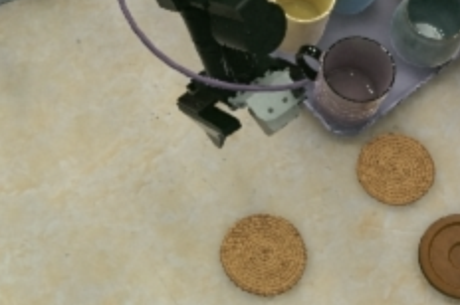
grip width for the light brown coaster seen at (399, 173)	10 centimetres
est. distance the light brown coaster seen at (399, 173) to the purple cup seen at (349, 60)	16 centimetres
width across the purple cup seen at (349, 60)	10 centimetres
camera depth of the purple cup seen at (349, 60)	172 centimetres
